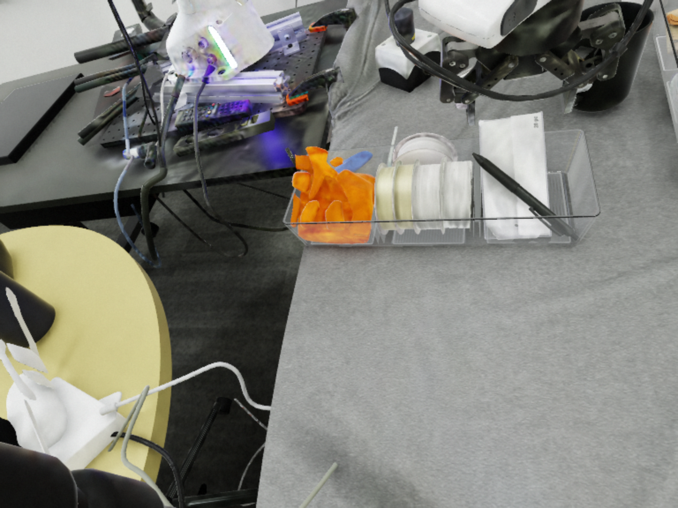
1. How far into the scene is the clear tray at (573, 146), counting from the camera? Roughly is fine. Spell it out.
Eighteen inches
2. How far into the scene is the point at (250, 495), counting from the camera? Roughly is fine. Spell it out.
Thirty-nine inches
3. How far into the scene is the point at (383, 51), counting from the camera? Roughly is fine. Spell it out.
Twenty-six inches
4. How far into the scene is the yellow spool at (401, 205), counting from the camera? Roughly is fine. Spell it out.
Eighteen inches
5. How far into the scene is the black pen at (509, 182), counting from the camera? Roughly is fine. Spell it out.
Seventeen inches
6. How far into the scene is the white spool at (455, 174), counting from the camera? Roughly is fine. Spell it out.
Seventeen inches
7. Of the point at (215, 6) and the point at (475, 497), which has the smaller depth?
The point at (475, 497)
8. Q: distance between the clear tray at (573, 146) and the black pen at (509, 182)? Roughly is fine. Spell it out.
Four inches
